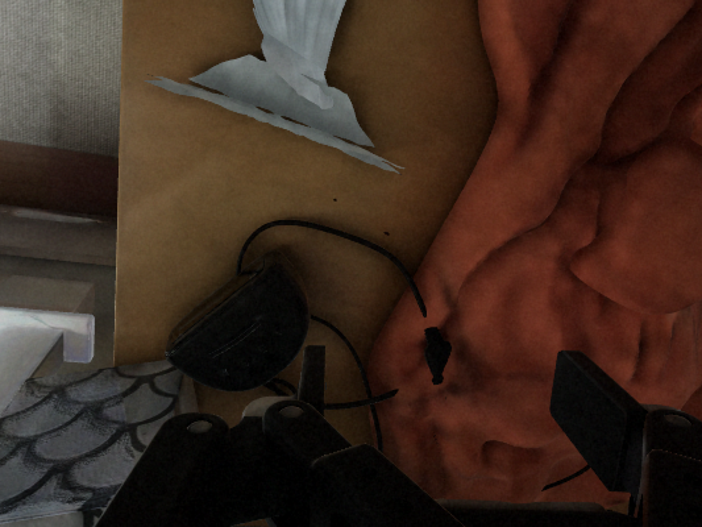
How far is the surface at [232, 218] from me, looking through this camera? A rough figure will do.
Answer:
Around 0.35 meters.
Need to know the nearer one: the surface at [681, 264] or the black cord at [240, 261].
Answer:
The surface at [681, 264].
Not the pixel distance, the real one: how far is the white paper wipe at [302, 70] from the black cord at [240, 261]? A rough figure will do.
Answer:
Around 0.13 meters.
Less than 0.8 meters between the lens and the surface at [560, 343]?
Answer:
Yes.
Next, the distance between the black electronic gadget at [207, 340] and the surface at [560, 343]. A rough figure will do.
Answer:
Around 0.22 meters.
how far between the surface at [681, 264] and the surface at [232, 218]
A rough figure will do.
Answer:
Around 0.26 meters.
Taking 0.4 meters as the threshold, is the white paper wipe at [302, 70] beyond it from the camera?
Answer:
No.
how far away is the black electronic gadget at [207, 340] from the camera in this shot
A rough figure will do.
Answer:
Around 0.33 meters.
